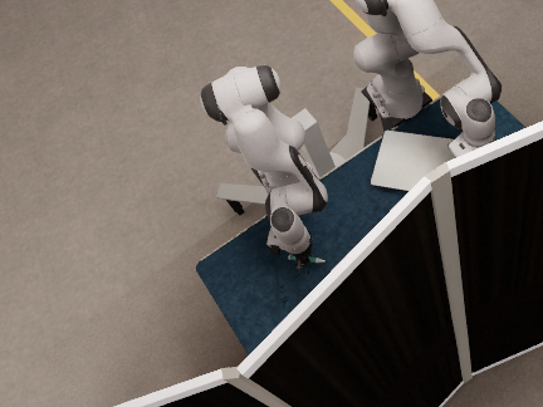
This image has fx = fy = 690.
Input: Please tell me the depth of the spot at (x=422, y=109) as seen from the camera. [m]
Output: around 2.46 m
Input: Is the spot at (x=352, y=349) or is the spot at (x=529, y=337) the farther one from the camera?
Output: the spot at (x=529, y=337)
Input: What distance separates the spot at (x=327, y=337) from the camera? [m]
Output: around 1.30 m
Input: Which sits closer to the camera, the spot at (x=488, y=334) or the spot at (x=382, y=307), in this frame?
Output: the spot at (x=382, y=307)
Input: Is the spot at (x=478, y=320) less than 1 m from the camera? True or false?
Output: false
